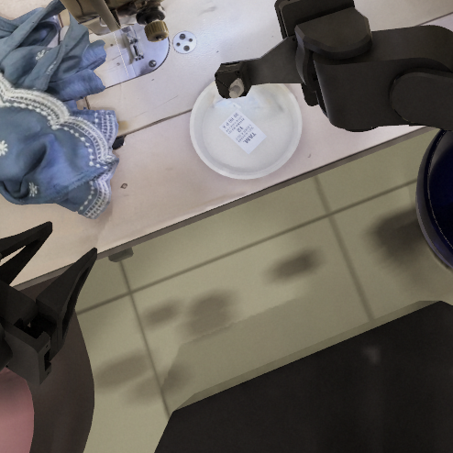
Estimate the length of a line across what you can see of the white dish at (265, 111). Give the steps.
Real span ≈ 10.9 cm
Opposite edges: (189, 128), (301, 133)
Apparent span = √((301 − 189)² + (133 − 128)²) = 112 px
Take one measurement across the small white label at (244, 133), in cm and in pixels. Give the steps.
Real span ≈ 4.0 cm
Opposite edges: (228, 118), (257, 144)
Apparent span = √((257 − 228)² + (144 − 118)²) = 39 px
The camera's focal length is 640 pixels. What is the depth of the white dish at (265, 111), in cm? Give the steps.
Distance from the camera = focal length × real span / apparent span = 640 × 10.9 / 112 = 62.3 cm
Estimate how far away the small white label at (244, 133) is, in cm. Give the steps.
Distance from the camera = focal length × real span / apparent span = 640 × 4.0 / 39 = 65.6 cm
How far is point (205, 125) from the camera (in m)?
0.64
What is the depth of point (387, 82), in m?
0.47
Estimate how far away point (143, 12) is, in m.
0.53
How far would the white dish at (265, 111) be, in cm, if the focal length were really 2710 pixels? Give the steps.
Distance from the camera = focal length × real span / apparent span = 2710 × 10.9 / 112 = 263.7 cm
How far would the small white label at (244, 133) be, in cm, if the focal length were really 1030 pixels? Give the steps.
Distance from the camera = focal length × real span / apparent span = 1030 × 4.0 / 39 = 105.6 cm
